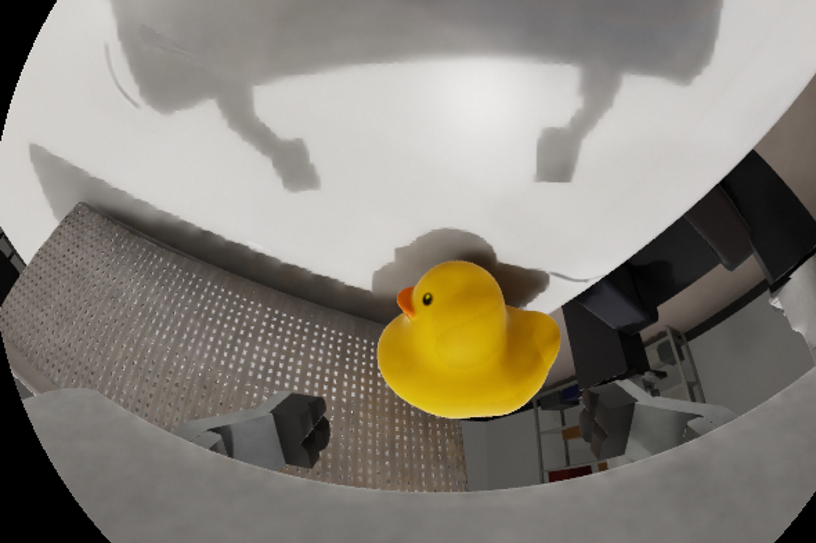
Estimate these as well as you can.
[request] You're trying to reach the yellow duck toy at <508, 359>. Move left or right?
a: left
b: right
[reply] b
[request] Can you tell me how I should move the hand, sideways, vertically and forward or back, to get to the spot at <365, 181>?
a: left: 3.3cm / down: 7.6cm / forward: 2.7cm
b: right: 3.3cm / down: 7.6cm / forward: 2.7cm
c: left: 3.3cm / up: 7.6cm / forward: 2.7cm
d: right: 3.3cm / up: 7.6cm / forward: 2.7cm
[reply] c
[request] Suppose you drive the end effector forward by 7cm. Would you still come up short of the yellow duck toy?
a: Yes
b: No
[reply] b
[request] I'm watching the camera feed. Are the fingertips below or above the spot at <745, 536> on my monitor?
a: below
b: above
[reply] b
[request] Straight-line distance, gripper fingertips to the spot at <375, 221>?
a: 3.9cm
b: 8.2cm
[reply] b
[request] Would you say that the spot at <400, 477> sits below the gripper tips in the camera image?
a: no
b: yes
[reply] b
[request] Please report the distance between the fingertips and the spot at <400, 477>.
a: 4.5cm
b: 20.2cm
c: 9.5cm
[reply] c
